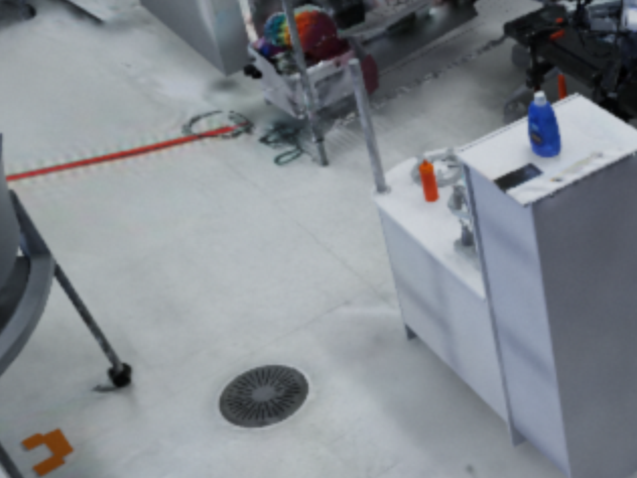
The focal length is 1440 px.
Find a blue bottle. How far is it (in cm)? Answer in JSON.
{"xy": [541, 142], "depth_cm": 274.8}
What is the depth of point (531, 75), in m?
3.381
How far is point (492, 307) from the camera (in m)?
3.093
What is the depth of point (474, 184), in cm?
288.1
